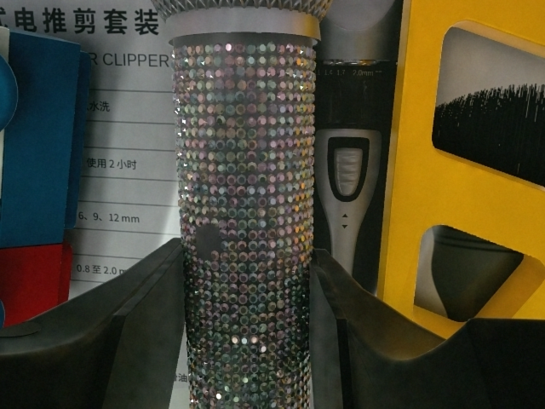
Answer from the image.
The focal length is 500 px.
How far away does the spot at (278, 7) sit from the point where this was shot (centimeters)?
Somewhere near 11.2 cm.
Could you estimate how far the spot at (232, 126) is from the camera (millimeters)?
Around 117 mm.
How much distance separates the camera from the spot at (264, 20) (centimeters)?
Its depth is about 11.1 cm.
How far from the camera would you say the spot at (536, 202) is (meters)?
Roughly 0.139 m from the viewpoint.
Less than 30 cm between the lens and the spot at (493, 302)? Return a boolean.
true
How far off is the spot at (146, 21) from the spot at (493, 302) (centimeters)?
About 14.5 cm, straight-line.
